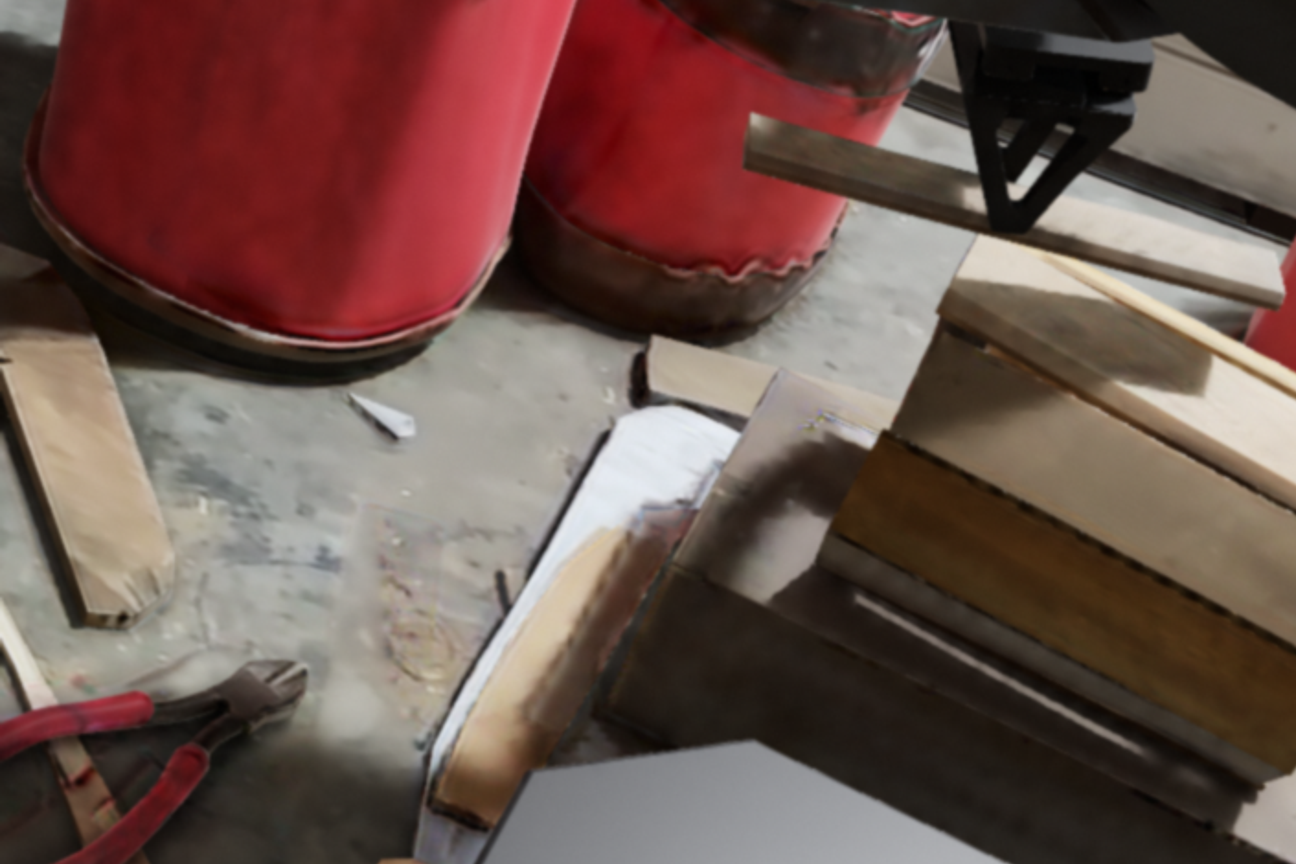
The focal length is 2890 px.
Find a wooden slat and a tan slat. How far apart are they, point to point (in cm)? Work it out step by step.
Wooden slat: at (872, 184), depth ≈ 114.2 cm
Tan slat: at (543, 704), depth ≈ 129.5 cm
Offset across the image ≈ 26.5 cm
Depth offset = 129.5 - 114.2 = 15.3 cm
Distance = √(offset across the image² + depth offset²) = √(26.5² + 15.3²) = 30.6 cm
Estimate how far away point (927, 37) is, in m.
1.48
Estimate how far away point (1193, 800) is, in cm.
127.8
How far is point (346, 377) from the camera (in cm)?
143.3
